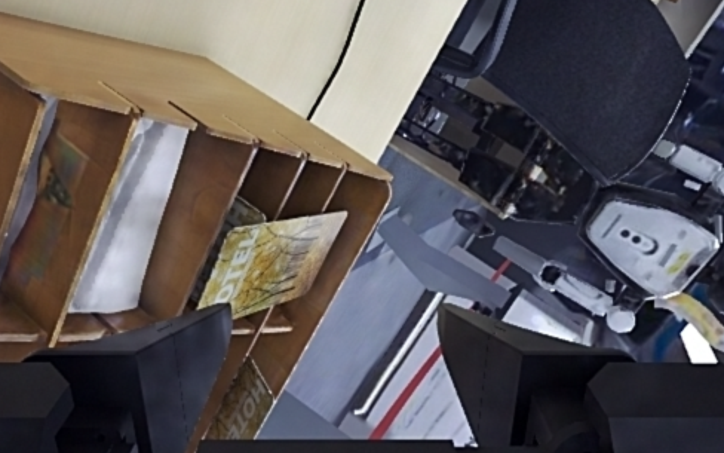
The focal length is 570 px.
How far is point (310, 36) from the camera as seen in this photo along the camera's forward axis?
0.400 metres

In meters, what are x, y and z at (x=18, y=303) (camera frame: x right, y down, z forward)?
(-0.137, 0.031, 0.223)

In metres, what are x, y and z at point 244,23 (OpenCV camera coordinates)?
(-0.069, -0.118, 0.332)

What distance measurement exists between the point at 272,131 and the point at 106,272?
3.61 inches

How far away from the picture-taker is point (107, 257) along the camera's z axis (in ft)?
0.764

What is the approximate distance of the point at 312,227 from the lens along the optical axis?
10.57 inches

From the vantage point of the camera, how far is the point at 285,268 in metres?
0.271

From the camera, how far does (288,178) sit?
248mm

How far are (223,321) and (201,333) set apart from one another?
2.0 centimetres

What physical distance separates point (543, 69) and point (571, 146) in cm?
17.8

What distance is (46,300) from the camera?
0.216 meters

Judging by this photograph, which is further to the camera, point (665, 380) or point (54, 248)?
point (54, 248)

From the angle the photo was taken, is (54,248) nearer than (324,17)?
Yes

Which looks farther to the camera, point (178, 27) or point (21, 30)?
point (178, 27)

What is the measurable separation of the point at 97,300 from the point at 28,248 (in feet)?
0.116

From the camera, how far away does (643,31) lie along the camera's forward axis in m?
1.172

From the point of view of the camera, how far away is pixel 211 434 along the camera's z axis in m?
0.349

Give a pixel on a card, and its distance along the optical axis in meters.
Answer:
[257, 260], 0.246 meters
